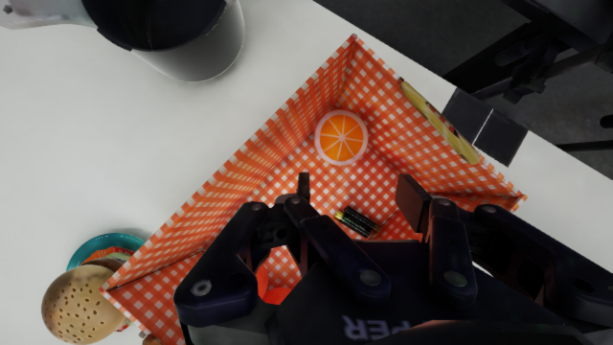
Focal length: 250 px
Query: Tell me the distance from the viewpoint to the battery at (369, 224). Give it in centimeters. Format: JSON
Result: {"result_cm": 27.4}
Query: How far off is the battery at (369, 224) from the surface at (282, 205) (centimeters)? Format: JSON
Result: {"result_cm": 16.9}
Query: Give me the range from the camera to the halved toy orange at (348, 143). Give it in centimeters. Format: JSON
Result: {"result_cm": 24.0}
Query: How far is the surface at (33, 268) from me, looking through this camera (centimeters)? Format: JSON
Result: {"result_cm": 27.0}
